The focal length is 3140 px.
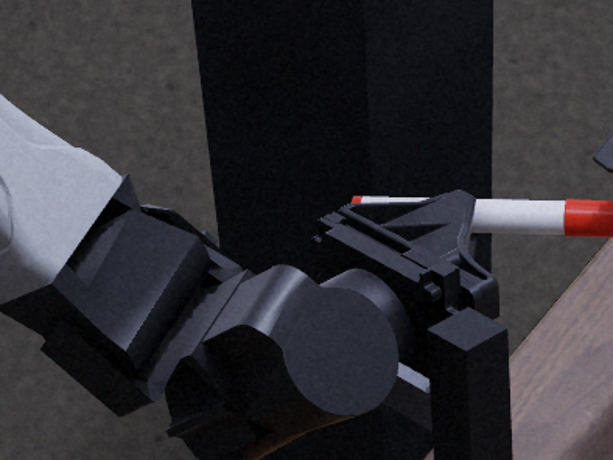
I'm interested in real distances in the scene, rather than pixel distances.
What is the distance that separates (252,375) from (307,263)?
0.837 meters

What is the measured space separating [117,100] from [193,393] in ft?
5.010

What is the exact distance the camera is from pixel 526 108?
287.9 centimetres

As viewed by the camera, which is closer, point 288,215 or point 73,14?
point 288,215

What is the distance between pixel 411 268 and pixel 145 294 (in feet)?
0.427

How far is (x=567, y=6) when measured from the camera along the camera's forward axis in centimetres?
294.5

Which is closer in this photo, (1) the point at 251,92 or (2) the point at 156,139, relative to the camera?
(1) the point at 251,92

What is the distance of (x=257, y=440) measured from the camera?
4.561 feet

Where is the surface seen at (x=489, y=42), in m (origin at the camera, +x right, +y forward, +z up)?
(0.122, 2.100, 0.125)

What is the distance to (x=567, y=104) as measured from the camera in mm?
2879

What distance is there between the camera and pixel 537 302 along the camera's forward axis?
2757mm

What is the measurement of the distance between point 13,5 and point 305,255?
2.871 feet

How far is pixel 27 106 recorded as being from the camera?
290.5cm

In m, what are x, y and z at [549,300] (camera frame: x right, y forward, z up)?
(0.214, 2.757, -0.062)

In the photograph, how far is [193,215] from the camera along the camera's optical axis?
2.826m

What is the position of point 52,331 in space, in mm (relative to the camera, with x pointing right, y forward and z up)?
(-113, 1391, -45)

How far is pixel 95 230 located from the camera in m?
1.406

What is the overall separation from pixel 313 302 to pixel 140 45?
5.327 feet

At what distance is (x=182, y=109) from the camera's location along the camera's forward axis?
2895 mm

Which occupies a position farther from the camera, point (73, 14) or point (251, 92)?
point (73, 14)

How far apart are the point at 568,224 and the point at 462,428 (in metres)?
0.179
